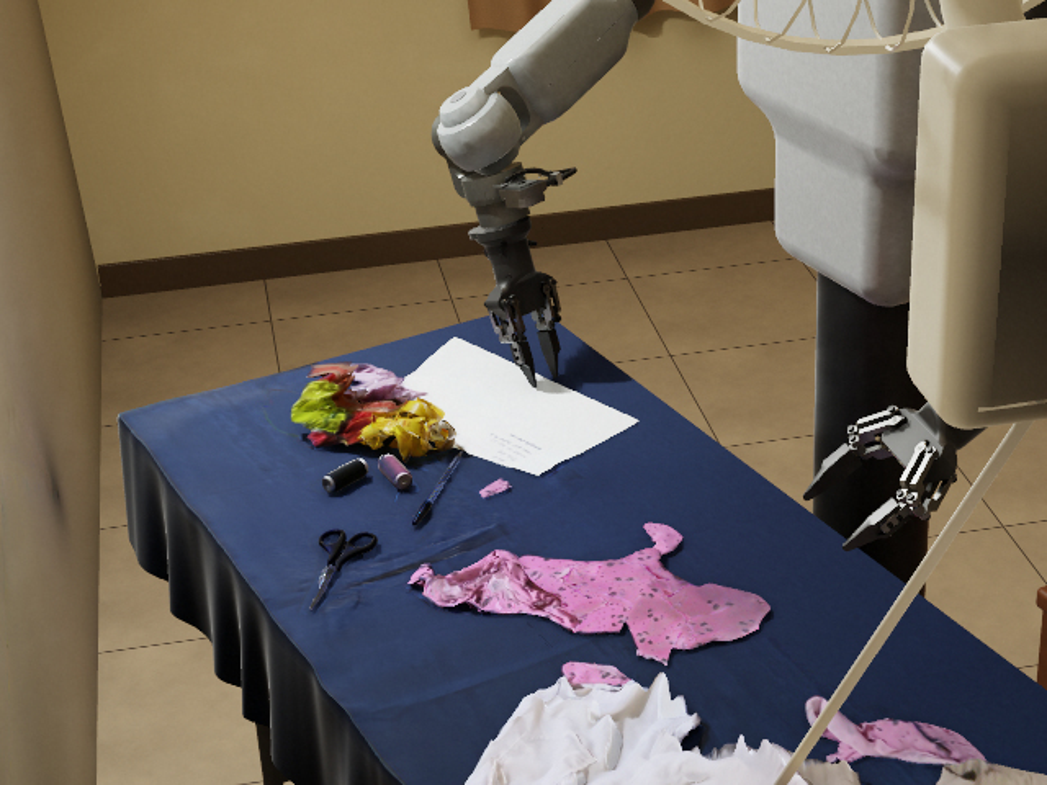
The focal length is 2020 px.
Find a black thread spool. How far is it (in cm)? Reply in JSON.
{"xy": [357, 471], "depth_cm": 224.3}
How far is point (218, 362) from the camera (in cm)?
424.8
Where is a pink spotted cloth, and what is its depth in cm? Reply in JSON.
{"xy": [609, 599], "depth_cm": 201.2}
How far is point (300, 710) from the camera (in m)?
1.994
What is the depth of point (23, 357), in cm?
302.0
